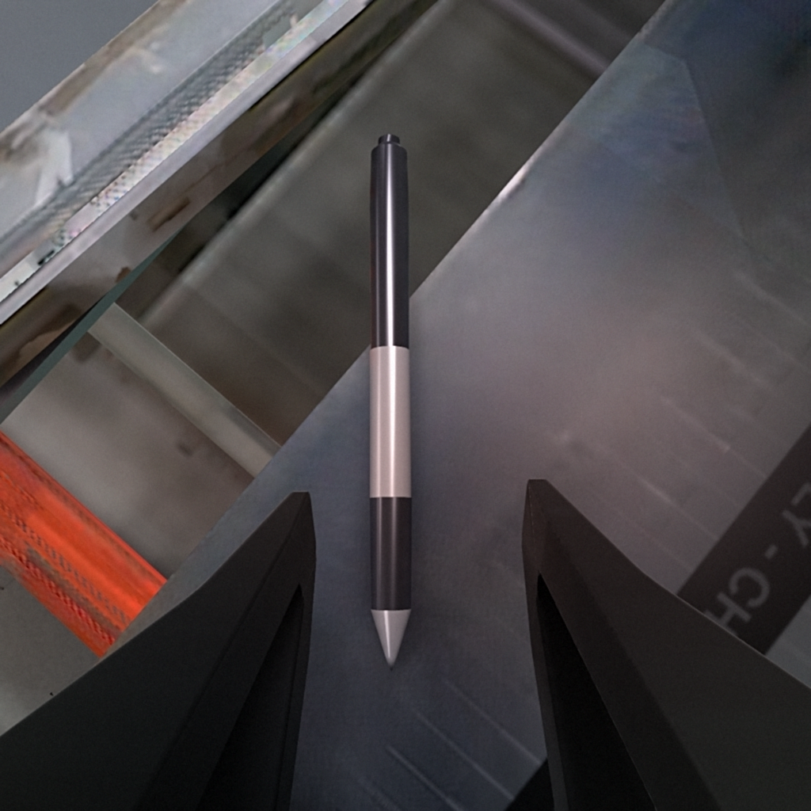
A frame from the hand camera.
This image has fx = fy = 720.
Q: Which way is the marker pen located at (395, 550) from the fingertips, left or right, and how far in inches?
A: 0.2 inches left.
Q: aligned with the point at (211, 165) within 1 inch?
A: No.
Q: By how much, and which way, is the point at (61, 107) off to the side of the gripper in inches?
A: 3.5 inches left.
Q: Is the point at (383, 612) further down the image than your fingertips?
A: Yes.
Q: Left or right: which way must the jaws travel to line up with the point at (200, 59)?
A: Left.
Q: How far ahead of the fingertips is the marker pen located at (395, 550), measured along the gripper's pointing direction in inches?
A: 1.5 inches.
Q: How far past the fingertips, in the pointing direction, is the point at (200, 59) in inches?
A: 4.5 inches.
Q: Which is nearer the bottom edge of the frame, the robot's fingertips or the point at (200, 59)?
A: The robot's fingertips.
